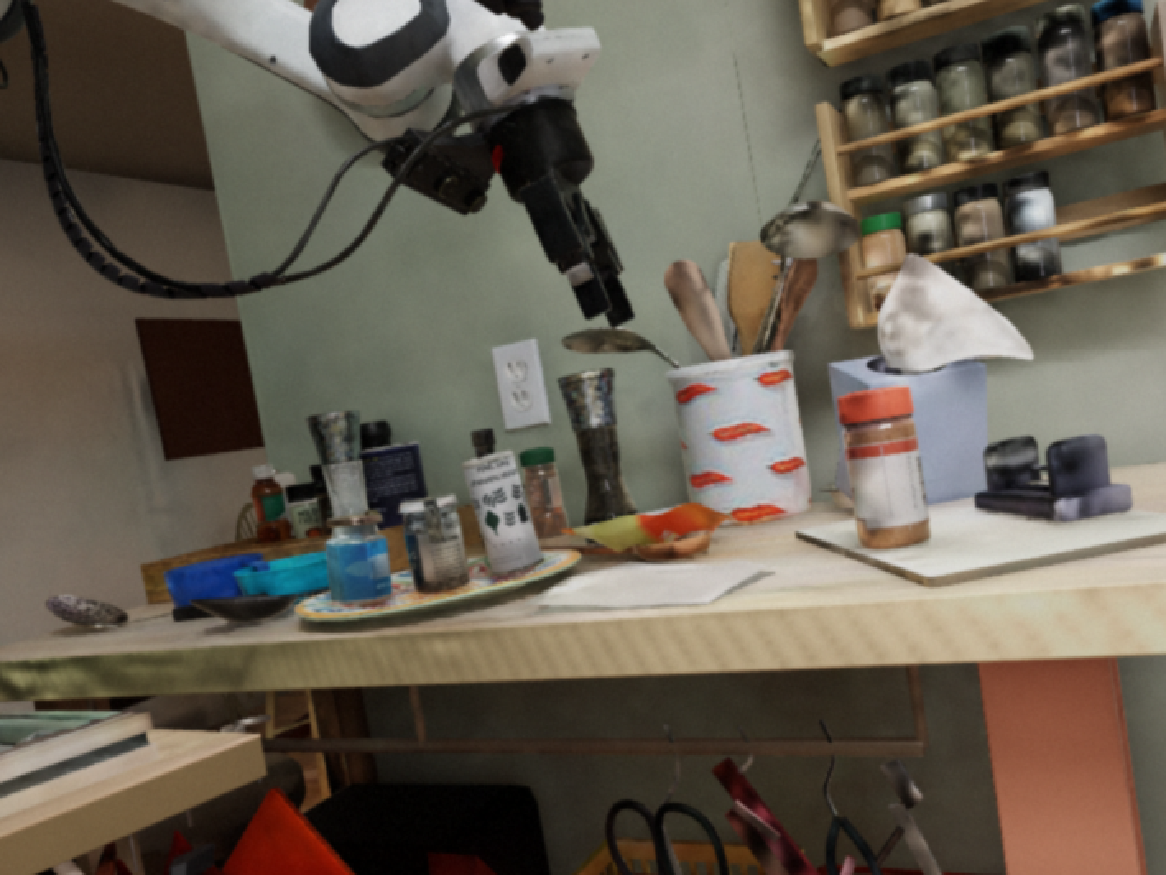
Please tell me how long the red capped spice jar at (867, 451) is. Tell me briefly. Answer: 9.5 centimeters.
The red capped spice jar at (867, 451) width? Tell me briefly. Answer: Looks like 5.2 centimeters.
